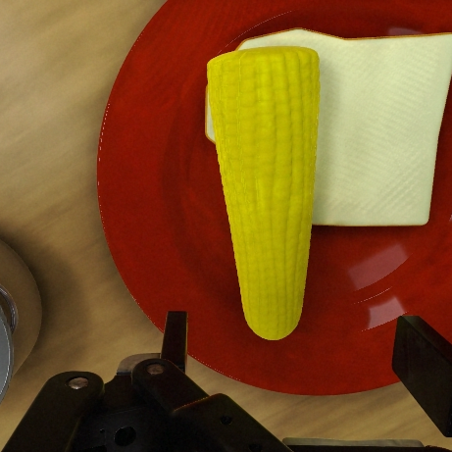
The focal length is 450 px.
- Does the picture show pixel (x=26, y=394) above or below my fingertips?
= Below
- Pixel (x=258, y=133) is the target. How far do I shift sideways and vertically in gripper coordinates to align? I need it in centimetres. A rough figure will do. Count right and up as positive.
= -1, 7
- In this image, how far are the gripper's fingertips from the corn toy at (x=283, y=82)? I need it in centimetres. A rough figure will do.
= 9
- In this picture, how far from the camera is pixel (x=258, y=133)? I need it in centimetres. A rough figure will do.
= 19
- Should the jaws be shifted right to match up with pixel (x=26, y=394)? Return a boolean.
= False
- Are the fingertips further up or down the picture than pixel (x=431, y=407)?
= Up
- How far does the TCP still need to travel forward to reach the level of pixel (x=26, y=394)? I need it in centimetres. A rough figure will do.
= 11
